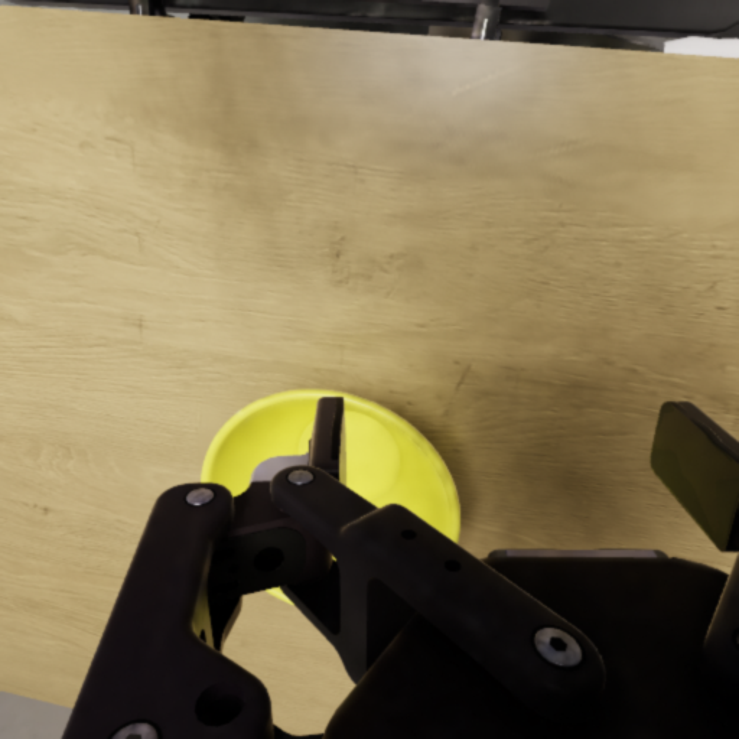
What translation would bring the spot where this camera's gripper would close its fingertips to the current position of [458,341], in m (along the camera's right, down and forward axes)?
(0.023, -0.031, 0.216)

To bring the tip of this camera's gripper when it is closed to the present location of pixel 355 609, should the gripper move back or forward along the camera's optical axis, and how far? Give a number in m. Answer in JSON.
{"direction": "back", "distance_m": 0.074}

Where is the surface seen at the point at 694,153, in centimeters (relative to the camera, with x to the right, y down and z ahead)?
(18.3, -12.1, 32.2)

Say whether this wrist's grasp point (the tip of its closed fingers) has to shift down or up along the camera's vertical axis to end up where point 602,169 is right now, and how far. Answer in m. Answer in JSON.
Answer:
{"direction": "up", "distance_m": 0.128}

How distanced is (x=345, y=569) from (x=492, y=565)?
0.02 meters

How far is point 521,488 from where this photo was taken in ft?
1.38

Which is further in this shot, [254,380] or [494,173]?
[254,380]

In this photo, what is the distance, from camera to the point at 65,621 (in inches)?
22.18

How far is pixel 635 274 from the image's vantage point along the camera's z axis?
351 mm

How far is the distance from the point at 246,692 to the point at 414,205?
12.83 inches

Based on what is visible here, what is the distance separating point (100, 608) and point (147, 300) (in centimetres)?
32.2

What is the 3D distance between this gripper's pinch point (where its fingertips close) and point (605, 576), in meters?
0.08

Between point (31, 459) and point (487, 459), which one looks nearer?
point (487, 459)

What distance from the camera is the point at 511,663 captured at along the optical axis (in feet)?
0.23

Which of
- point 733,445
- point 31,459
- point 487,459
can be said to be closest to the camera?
point 733,445

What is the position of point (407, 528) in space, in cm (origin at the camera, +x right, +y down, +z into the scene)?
(0.6, 2.5, 9.1)

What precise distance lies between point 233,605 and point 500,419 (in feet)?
1.03

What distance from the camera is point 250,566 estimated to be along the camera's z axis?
10.9 centimetres

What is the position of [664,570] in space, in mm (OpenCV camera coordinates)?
(48, 32, 93)

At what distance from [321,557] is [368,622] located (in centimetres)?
2.3

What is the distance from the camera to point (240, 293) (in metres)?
0.40

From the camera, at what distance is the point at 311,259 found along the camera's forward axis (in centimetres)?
38.4

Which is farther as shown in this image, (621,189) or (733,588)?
(621,189)

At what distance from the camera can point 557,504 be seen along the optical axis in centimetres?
41.9

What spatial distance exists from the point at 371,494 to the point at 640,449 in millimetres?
194

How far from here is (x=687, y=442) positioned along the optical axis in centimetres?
14.3

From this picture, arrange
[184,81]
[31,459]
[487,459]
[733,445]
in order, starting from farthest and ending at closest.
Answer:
1. [31,459]
2. [487,459]
3. [184,81]
4. [733,445]
